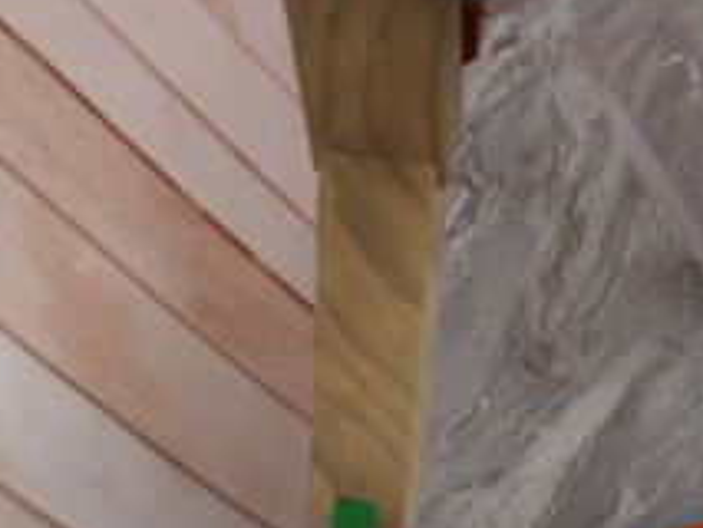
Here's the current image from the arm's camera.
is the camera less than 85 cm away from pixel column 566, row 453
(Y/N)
Y
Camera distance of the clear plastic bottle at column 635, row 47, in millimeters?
About 485 mm.
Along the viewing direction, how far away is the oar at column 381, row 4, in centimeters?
It's 11.6 cm away.
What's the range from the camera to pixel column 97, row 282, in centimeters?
I'd say 60.7 cm.
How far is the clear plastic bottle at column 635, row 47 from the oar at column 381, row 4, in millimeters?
Just about 385 mm.
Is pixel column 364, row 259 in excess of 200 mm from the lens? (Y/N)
N
